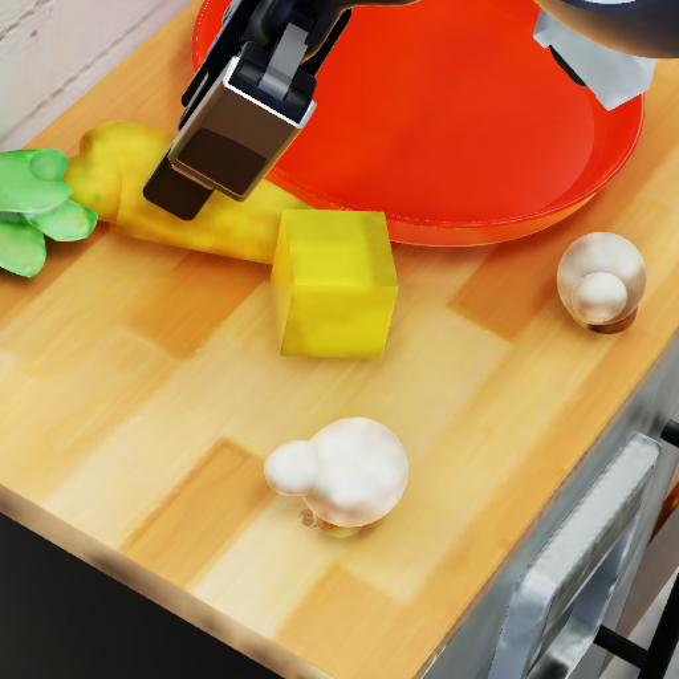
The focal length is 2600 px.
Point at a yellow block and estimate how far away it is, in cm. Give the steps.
Position in the image: (349, 249)
Endpoints: (332, 356), (335, 210)
Size in pixels = √((335 - 332)² + (356 - 210)²) = 146 px
Real size ≈ 5.3 cm
Distance from the camera = focal length × real size / size in pixels = 2600 × 5.3 / 146 = 94.4 cm
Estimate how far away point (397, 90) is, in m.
1.05
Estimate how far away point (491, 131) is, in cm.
103.9
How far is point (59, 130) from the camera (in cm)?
100.5
